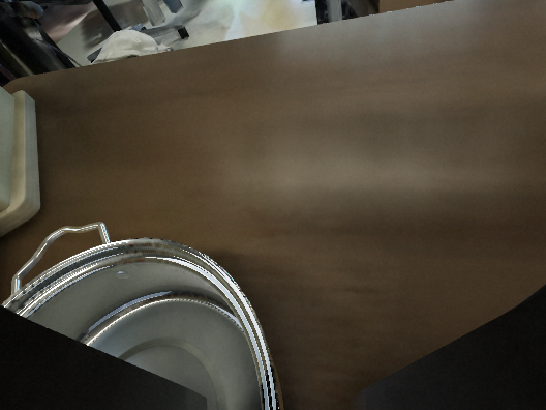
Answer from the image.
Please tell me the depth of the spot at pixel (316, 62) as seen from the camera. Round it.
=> Around 17 centimeters.
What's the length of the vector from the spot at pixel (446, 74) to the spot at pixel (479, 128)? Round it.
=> Around 4 centimeters.
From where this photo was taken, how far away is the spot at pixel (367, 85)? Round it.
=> Around 15 centimeters.
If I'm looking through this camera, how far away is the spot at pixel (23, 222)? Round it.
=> Around 16 centimeters.
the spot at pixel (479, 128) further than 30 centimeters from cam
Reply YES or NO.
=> NO.
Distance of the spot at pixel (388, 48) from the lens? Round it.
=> Around 16 centimeters.
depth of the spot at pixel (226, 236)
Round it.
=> Around 12 centimeters.
